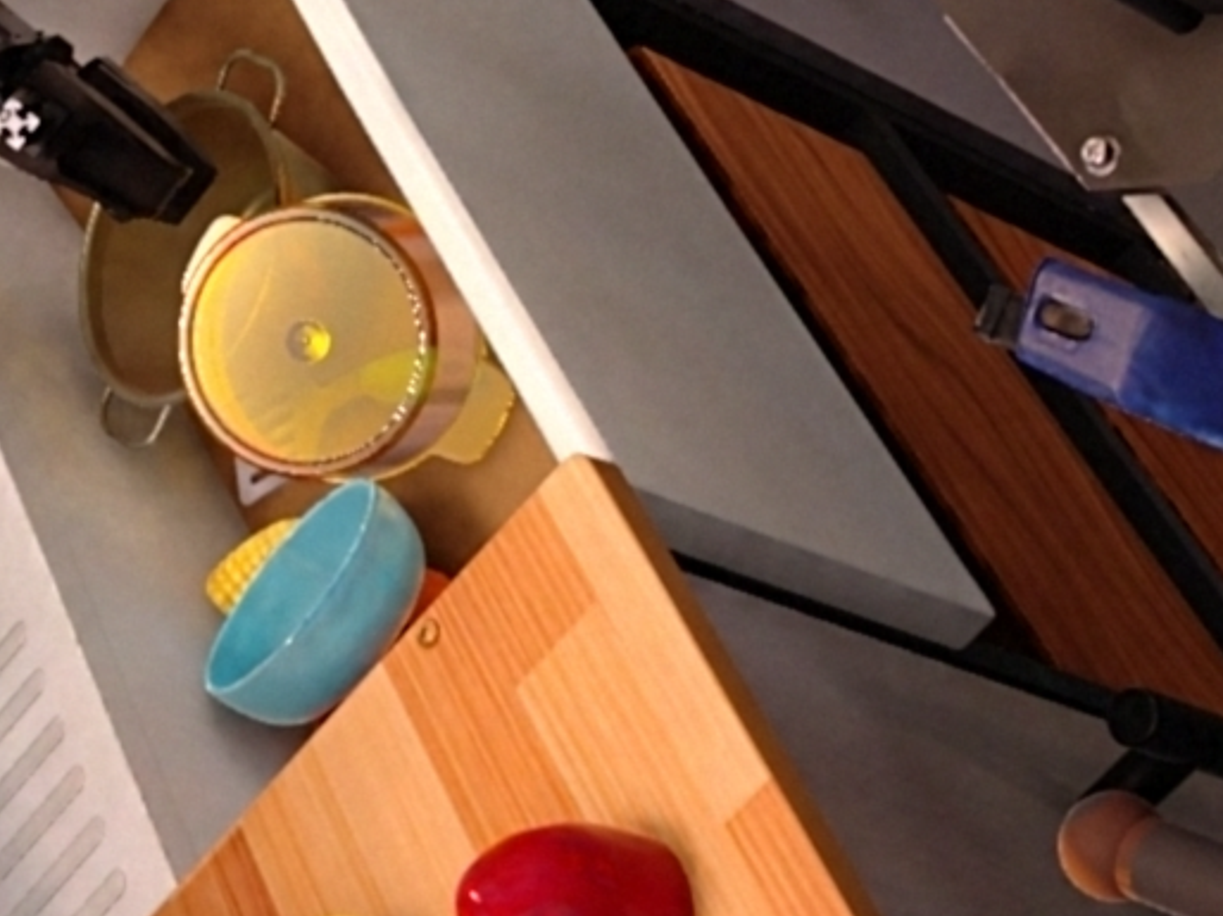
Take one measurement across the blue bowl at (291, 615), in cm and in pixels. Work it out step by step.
Actual span ≈ 6.9 cm
Edge pixels: (246, 713), (400, 507)
Span in pixels = √((400 - 246)² + (713 - 507)²) = 257 px
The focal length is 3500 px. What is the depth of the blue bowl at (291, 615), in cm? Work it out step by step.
Depth = focal length × actual span / span in pixels = 3500 × 6.9 / 257 = 94.0 cm
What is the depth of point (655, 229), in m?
0.966
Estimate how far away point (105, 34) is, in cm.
111.1
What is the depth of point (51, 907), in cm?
91.7
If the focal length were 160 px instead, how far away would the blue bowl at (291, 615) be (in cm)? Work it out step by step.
Depth = focal length × actual span / span in pixels = 160 × 6.9 / 257 = 4.3 cm
